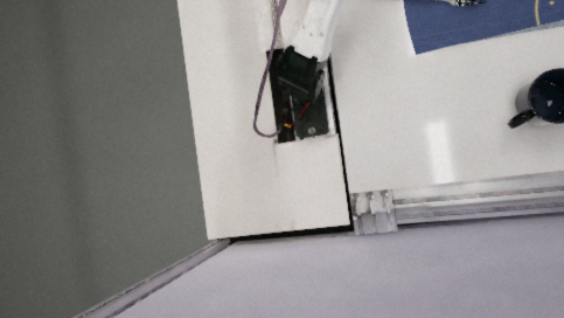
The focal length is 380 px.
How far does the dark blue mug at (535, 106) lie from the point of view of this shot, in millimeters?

In this image, the depth of the dark blue mug at (535, 106) is roughly 712mm.

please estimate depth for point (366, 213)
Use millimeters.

Point (366, 213) has a depth from the camera of 808mm.

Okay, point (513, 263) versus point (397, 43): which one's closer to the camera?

Depth-wise, of point (513, 263) and point (397, 43), the nearer is point (513, 263).

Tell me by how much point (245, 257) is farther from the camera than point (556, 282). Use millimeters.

Measured from the camera, point (245, 257) sits behind point (556, 282) by 336mm.

